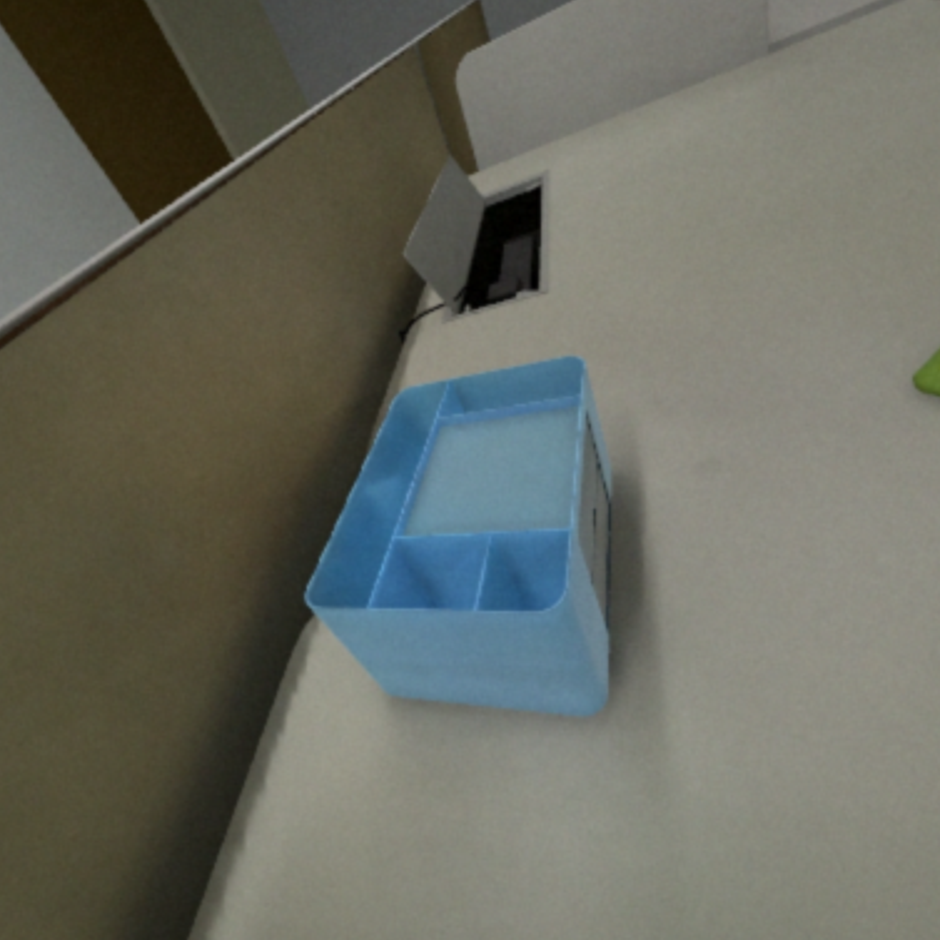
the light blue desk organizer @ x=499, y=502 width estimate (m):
0.174
